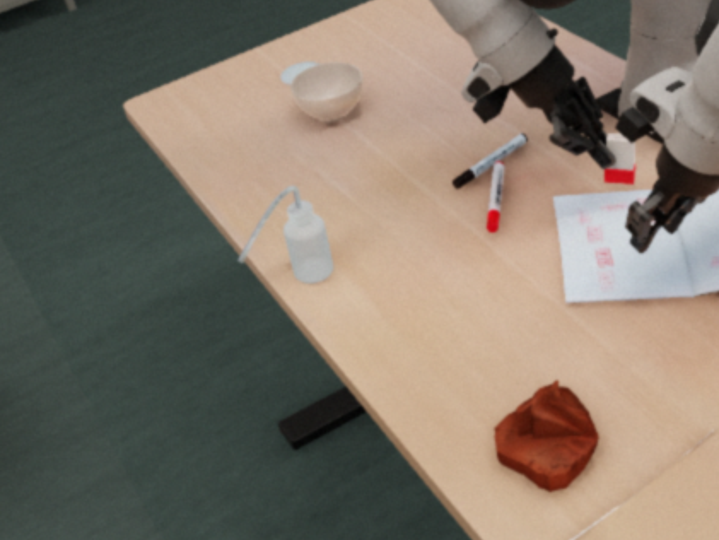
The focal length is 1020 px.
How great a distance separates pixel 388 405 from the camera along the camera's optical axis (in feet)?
3.787

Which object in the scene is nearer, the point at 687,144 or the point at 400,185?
the point at 687,144

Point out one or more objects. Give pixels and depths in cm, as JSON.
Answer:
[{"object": "white squeeze bottle", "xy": [308, 243], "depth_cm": 129.3}, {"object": "brown cloth", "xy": [547, 438], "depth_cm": 105.3}, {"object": "bowl", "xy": [333, 101], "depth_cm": 158.0}]

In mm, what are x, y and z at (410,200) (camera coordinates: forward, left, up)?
(1447, -72, 98)

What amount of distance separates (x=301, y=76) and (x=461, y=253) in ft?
1.595

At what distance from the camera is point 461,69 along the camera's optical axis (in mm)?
1709

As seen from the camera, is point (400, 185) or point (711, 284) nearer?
point (711, 284)

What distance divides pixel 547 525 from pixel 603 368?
223 mm

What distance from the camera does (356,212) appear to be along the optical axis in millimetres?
1445

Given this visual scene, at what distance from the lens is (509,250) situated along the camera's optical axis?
133.2 cm

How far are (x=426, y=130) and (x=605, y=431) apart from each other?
25.57 inches

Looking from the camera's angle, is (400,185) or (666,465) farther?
(400,185)

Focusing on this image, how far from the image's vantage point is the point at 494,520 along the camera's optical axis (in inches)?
40.02

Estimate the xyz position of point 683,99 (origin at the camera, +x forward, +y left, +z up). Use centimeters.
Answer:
(101.6, -32.0, 16.7)

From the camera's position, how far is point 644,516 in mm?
980

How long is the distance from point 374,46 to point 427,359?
31.24 inches

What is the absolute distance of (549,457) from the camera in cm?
102.4

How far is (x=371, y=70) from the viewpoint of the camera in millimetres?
1750
